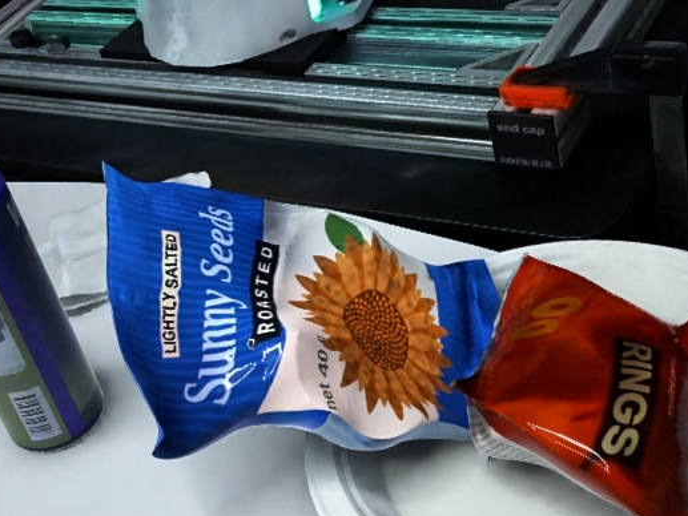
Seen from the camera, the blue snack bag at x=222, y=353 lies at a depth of 480 mm.
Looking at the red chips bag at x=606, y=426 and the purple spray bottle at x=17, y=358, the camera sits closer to the red chips bag.
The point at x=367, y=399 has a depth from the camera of 491 mm.
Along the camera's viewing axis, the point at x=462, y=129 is 686 mm out.
